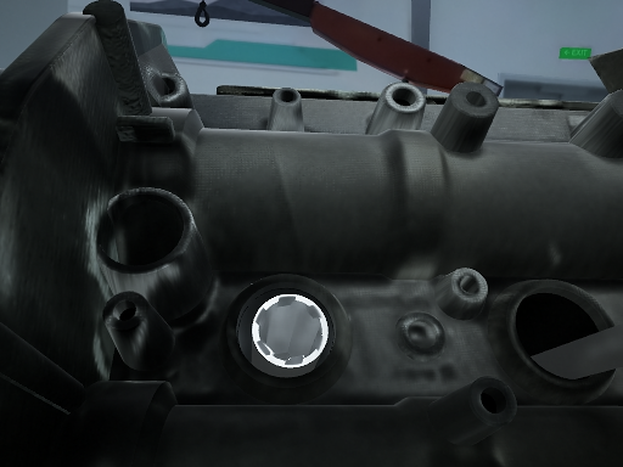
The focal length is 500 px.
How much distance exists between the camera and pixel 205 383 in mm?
140

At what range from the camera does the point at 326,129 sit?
0.628 ft

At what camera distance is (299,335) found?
158 millimetres

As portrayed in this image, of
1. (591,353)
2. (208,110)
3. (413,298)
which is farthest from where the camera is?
(208,110)

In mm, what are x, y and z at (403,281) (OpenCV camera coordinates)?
(30, 15, 161)

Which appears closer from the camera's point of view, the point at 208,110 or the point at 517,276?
the point at 517,276

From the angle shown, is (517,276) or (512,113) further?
(512,113)

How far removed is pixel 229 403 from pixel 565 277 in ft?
0.377

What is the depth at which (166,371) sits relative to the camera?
0.141 meters

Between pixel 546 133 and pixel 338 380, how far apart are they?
0.131 metres

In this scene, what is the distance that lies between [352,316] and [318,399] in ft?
0.089

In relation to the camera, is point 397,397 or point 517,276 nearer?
point 397,397

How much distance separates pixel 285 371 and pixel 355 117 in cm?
10.6

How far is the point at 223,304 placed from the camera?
0.153m

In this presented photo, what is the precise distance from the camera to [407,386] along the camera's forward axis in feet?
0.473

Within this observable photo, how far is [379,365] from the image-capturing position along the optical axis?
0.481ft

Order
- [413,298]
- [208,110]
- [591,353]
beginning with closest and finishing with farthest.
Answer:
[591,353], [413,298], [208,110]

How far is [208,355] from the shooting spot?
145 millimetres

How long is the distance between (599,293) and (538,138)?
66 millimetres

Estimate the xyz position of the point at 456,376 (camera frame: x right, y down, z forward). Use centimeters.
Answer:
(4.3, 4.2, 14.7)

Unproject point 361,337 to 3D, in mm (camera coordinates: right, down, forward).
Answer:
(15, 31, 151)

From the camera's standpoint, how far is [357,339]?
0.493 ft
